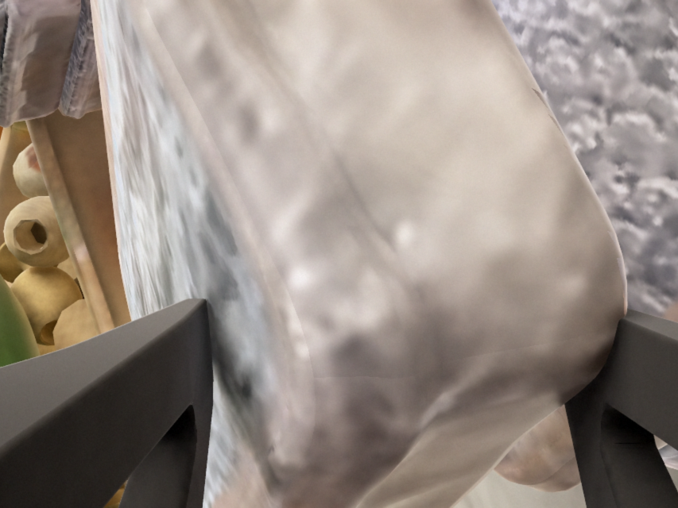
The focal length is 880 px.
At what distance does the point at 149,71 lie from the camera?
0.328 ft

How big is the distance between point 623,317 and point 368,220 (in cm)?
2.8

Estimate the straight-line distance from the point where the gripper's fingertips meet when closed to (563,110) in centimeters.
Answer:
7.3

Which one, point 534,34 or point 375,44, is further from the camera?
point 534,34

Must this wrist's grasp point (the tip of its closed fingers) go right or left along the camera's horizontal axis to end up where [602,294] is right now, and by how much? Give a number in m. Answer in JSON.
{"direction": "right", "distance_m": 0.020}

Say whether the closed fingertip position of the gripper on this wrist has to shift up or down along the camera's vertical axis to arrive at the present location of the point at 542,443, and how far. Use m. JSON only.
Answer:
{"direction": "down", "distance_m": 0.031}

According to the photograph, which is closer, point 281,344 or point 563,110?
point 281,344

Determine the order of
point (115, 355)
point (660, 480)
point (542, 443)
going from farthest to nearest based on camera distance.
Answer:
1. point (542, 443)
2. point (660, 480)
3. point (115, 355)

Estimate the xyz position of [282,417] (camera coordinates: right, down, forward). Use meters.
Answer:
(-0.006, 0.017, 0.094)

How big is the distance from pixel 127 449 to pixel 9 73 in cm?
45.4

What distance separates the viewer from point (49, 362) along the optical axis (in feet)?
0.223

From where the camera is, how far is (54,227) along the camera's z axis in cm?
60.3

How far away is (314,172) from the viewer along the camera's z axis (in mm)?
89

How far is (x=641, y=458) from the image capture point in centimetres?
9.6

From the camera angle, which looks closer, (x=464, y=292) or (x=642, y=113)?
(x=464, y=292)

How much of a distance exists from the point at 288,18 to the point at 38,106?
18.57 inches

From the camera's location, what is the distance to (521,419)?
0.105 meters

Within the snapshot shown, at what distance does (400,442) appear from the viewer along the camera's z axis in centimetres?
8.8

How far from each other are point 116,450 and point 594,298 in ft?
0.159

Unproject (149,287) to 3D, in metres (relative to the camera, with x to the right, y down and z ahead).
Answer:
(-0.034, 0.006, 0.156)

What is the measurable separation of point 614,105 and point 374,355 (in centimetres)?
8.8

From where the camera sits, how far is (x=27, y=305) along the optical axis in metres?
0.607

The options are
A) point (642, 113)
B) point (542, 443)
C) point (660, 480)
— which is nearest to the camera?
point (660, 480)

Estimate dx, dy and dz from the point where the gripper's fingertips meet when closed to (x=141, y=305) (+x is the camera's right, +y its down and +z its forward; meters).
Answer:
(-0.047, -0.001, 0.071)

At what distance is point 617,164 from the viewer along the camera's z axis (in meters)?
0.155

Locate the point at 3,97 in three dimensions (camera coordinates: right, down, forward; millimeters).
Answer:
(-191, -89, 500)

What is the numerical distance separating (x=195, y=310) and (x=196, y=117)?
0.069ft
